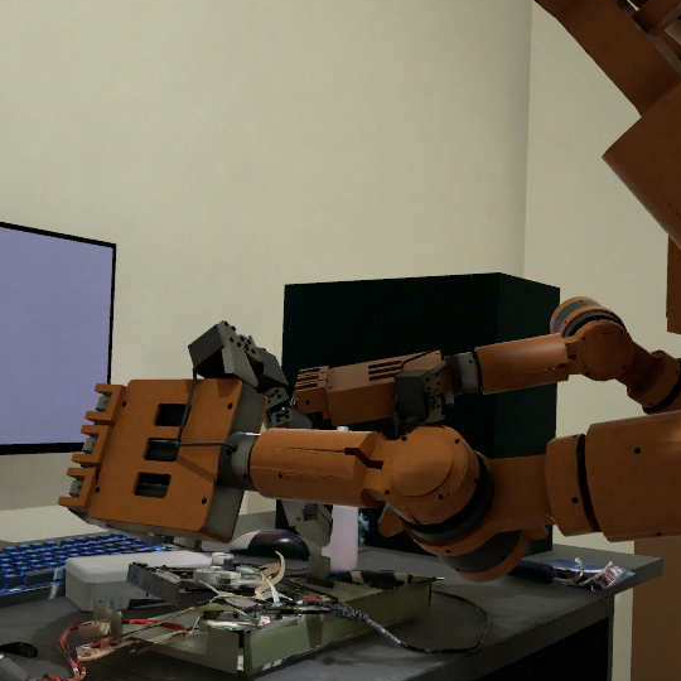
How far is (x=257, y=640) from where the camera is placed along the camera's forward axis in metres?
0.743

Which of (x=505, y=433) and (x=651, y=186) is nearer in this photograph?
(x=651, y=186)

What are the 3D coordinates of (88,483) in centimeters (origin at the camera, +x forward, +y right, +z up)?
(72.6, -19.8, -11.3)

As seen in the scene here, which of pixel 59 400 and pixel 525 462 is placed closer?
pixel 525 462

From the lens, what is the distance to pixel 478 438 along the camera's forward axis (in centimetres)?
131.2

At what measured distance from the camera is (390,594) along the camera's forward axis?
0.915m

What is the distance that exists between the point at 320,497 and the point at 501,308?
2.474 feet

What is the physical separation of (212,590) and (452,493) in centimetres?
38.8

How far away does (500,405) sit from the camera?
1.310 metres

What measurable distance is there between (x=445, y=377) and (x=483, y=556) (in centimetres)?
31.6

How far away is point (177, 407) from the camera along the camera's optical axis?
0.722 m

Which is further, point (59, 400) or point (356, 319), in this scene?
point (356, 319)

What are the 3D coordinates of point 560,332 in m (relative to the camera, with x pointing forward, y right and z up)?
(1.001, 0.236, 0.009)

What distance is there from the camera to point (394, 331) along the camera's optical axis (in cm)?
141.2

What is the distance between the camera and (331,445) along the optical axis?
0.608 m

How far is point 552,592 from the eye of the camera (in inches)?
44.61

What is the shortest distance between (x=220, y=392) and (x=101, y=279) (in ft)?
2.544
